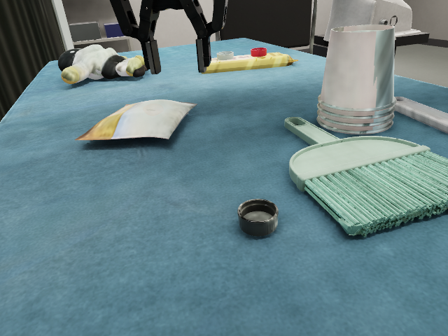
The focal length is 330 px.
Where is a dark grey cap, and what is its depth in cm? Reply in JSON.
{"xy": [253, 218], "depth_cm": 21.7}
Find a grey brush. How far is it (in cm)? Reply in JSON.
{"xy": [438, 120], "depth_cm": 32.5}
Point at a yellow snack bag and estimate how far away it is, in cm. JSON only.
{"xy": [239, 63], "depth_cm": 63.1}
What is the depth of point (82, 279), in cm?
18.5
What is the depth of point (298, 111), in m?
0.406
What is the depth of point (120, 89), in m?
0.569
